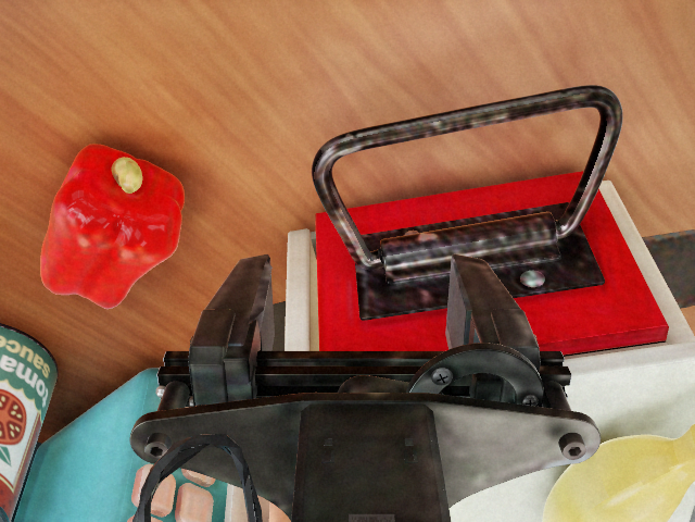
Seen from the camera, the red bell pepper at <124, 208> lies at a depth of 0.253 meters.
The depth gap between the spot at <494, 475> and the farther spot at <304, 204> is 0.138 meters.
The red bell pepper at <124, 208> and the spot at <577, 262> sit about 0.162 meters from each other.
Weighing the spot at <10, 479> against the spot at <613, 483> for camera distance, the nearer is the spot at <613, 483>.
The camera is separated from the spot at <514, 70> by 0.262 meters.
